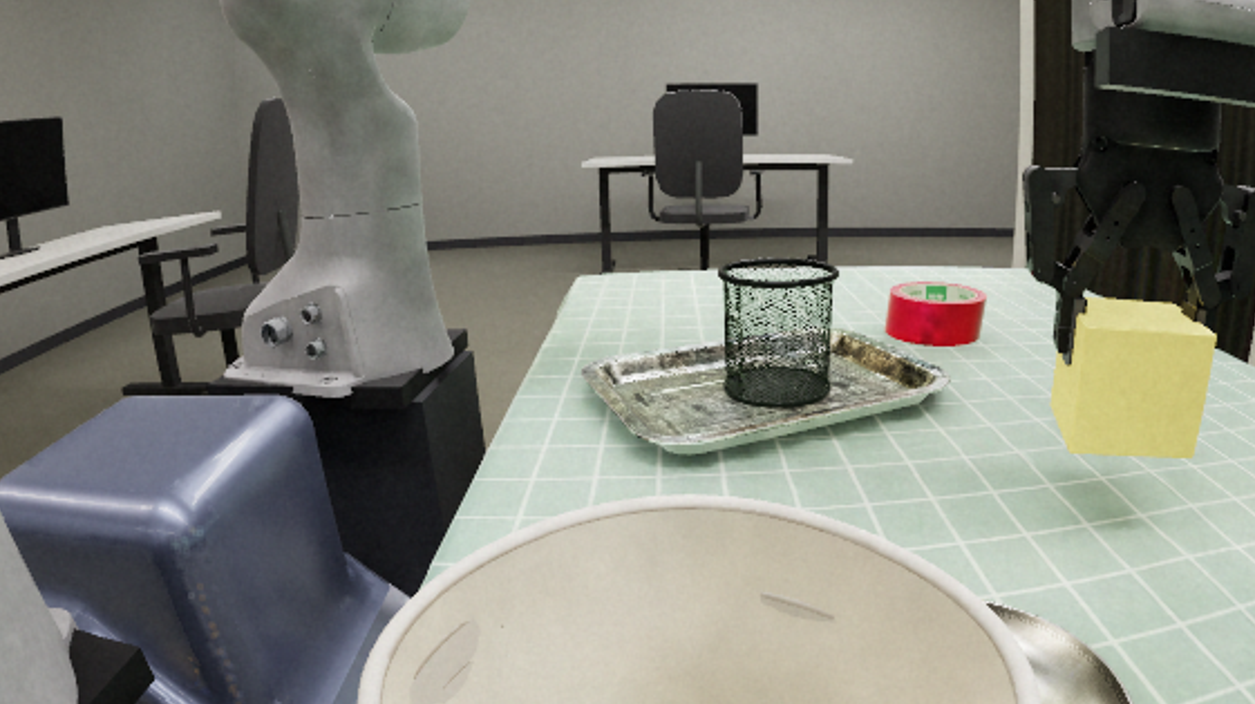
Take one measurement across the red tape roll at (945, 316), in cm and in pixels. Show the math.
Actual size ≈ 9.4 cm
Opposite edges: (888, 307), (981, 320)
Size in the image = √((981 - 888)² + (320 - 307)²) = 94 px
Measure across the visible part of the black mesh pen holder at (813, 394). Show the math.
Actual size ≈ 7.7 cm
Opposite edges: (724, 333), (829, 333)
Size in the image = 829 - 724 = 105 px
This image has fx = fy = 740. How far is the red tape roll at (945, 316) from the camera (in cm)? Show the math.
Distance from the camera = focal length · actual size / size in the image = 740 · 9.4 / 94 = 74.0 cm
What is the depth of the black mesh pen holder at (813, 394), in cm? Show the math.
Distance from the camera = focal length · actual size / size in the image = 740 · 7.7 / 105 = 54.3 cm
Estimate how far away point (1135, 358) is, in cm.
33.0
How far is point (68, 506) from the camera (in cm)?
30.8
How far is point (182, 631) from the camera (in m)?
0.325
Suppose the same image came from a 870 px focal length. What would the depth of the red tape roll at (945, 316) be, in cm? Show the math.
Distance from the camera = focal length · actual size / size in the image = 870 · 9.4 / 94 = 87.0 cm
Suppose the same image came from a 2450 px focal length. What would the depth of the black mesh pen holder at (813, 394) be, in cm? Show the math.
Distance from the camera = focal length · actual size / size in the image = 2450 · 7.7 / 105 = 179.7 cm
